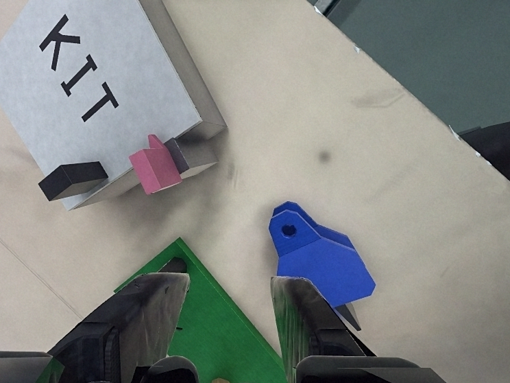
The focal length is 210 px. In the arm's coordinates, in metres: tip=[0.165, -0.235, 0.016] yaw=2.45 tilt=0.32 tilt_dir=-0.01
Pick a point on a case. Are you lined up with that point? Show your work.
Case: at (123, 119)
Going straight down, the gripper lands at: (260, 216)
Offset right in the image ≈ -0.077 m
Offset up in the image ≈ 0.071 m
Image right, in the arm's axes = (cos(yaw), sin(yaw)) = (cos(2.45), sin(2.45)) = (-0.770, 0.638)
Image up, in the arm's axes = (-sin(yaw), cos(yaw)) = (-0.638, -0.770)
Move = offset right × image right + offset up × image up = -0.077 × (-0.770, 0.638) + 0.071 × (-0.638, -0.770) = (0.014, -0.104) m
New position = tip + move = (0.165, -0.235) + (0.014, -0.104) = (0.179, -0.339) m
Length of the move = √(0.014² + (-0.104)²) = 0.105 m
Lined up (within 0.02 m)? 0.105 ≥ 0.02, so no
